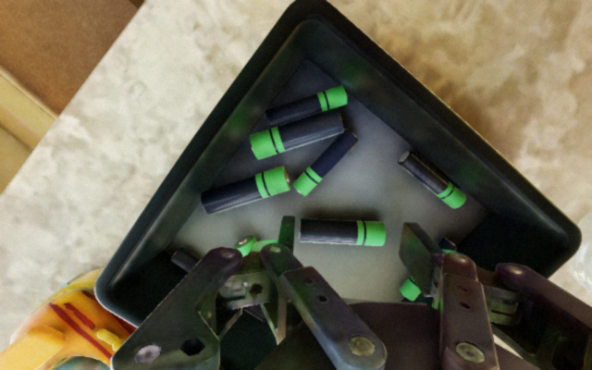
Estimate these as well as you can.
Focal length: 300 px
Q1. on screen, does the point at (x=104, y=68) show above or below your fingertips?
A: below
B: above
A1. B

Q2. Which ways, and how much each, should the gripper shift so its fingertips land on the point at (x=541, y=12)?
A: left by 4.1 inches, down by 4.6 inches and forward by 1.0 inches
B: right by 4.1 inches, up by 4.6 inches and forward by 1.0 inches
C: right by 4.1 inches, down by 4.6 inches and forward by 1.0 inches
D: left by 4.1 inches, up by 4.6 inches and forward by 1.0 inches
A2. B

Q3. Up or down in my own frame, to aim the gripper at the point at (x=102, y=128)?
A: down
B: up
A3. B

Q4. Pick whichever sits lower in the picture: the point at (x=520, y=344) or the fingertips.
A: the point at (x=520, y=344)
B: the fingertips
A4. A

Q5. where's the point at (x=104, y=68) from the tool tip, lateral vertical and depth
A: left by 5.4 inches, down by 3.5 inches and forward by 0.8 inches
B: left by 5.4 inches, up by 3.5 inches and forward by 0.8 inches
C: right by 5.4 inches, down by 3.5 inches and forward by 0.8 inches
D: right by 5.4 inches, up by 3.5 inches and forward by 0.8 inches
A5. B

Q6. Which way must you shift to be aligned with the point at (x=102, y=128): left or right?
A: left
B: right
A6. A

